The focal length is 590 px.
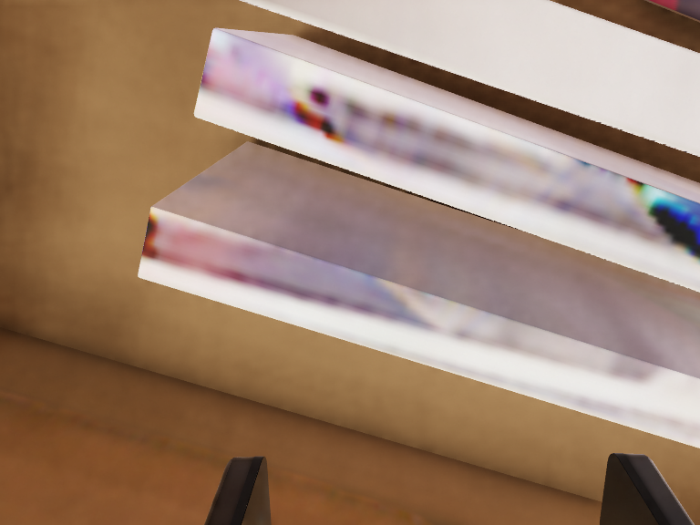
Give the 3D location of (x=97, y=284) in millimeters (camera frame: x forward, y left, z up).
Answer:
(271, 112, -10)

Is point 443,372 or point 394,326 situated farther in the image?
point 443,372

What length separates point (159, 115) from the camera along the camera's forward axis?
0.242 m

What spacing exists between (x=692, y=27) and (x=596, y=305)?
0.116 meters

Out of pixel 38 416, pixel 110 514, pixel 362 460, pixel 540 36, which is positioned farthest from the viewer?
pixel 362 460

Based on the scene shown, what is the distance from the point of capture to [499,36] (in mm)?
130

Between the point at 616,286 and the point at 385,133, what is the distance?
4.72 inches

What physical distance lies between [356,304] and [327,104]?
0.051 metres

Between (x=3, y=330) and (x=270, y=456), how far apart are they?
138mm

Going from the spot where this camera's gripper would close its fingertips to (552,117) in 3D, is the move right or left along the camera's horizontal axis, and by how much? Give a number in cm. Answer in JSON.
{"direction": "right", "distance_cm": 6.2}

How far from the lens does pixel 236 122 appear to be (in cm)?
14.1

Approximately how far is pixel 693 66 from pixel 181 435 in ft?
0.734

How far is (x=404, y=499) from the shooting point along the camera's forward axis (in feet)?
0.825

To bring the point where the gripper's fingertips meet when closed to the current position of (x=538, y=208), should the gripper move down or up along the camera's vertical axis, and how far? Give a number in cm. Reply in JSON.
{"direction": "up", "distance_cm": 5.8}

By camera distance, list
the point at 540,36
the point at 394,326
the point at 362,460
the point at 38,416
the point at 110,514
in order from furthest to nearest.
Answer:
1. the point at 362,460
2. the point at 38,416
3. the point at 110,514
4. the point at 394,326
5. the point at 540,36

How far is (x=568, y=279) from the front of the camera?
200 mm

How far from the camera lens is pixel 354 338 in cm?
15.8

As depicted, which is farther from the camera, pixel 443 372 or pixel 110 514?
pixel 443 372

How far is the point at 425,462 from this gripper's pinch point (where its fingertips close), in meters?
0.162

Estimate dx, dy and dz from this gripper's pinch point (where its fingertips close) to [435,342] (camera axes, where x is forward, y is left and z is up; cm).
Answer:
(3.1, -0.5, 2.3)

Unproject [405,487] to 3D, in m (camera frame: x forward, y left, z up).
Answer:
(0.259, -0.024, -0.099)

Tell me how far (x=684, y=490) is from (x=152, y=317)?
0.883 feet

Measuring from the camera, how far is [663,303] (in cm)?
20.7

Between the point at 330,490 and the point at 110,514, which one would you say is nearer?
the point at 110,514

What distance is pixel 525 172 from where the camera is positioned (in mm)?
139

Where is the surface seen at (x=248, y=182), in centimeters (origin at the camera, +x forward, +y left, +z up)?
(19.1, 3.2, 2.6)

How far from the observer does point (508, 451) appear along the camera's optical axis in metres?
0.283
